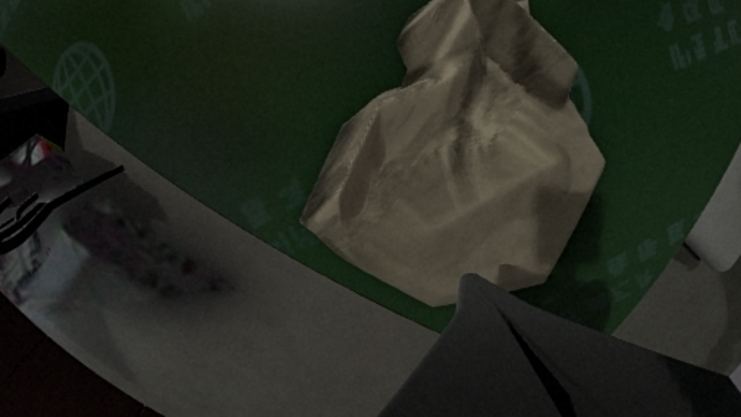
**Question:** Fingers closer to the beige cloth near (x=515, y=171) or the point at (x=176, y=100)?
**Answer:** beige cloth near (x=515, y=171)

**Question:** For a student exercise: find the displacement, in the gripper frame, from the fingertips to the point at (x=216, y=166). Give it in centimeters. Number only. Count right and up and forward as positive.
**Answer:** (-13.7, 0.7, 11.1)

